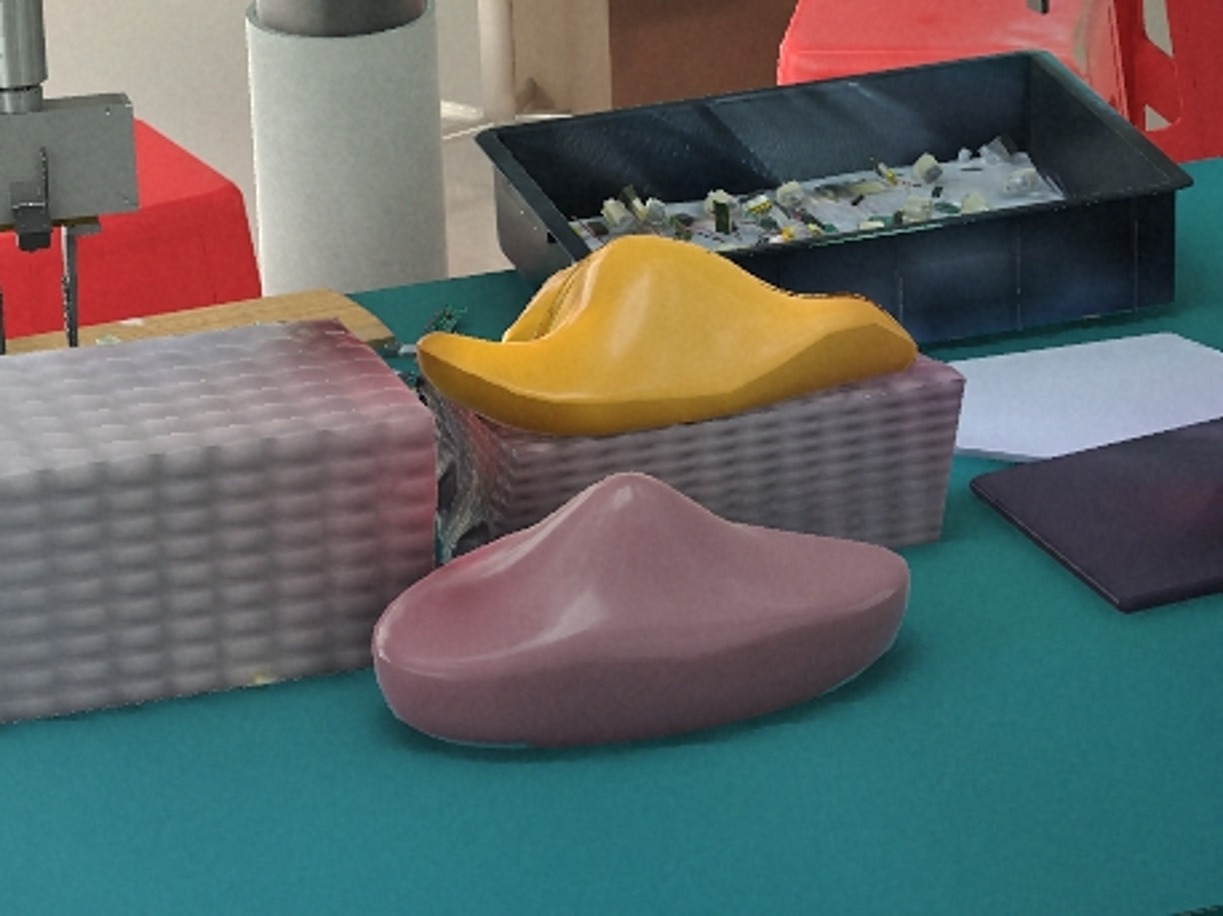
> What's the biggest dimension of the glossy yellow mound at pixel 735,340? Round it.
32 cm
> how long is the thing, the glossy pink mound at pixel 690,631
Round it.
38 cm
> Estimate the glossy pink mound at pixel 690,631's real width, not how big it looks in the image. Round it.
18 cm
